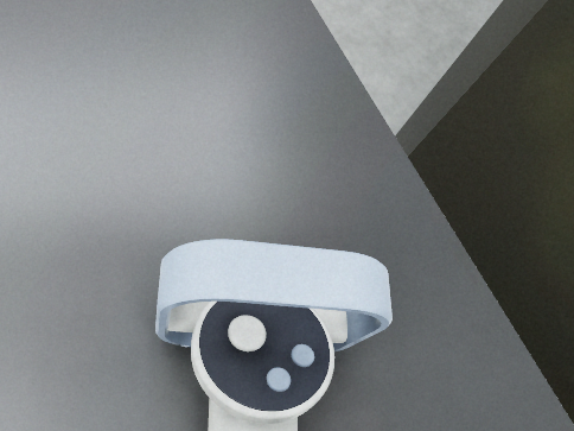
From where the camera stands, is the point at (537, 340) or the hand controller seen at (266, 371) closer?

hand controller seen at (266, 371)

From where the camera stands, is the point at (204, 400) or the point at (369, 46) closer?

point at (204, 400)

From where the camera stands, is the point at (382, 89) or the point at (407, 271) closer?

point at (407, 271)

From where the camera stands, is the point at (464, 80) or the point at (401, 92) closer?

point at (464, 80)

